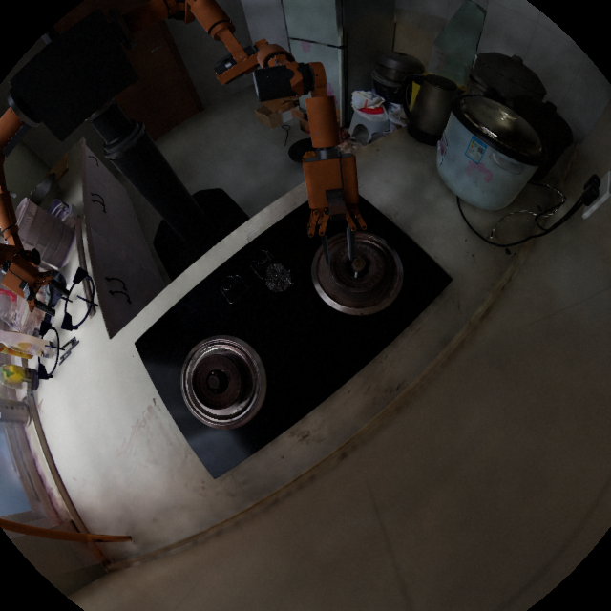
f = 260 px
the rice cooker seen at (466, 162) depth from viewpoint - 50.4 centimeters
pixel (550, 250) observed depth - 36.5 centimeters
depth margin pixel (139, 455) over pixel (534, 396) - 35.6 centimeters
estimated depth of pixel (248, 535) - 32.5 centimeters
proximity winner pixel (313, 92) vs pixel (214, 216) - pixel (313, 92)
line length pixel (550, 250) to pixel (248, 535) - 80.8 centimeters
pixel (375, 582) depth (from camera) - 9.7 centimeters
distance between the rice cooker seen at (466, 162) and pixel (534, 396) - 60.6 centimeters
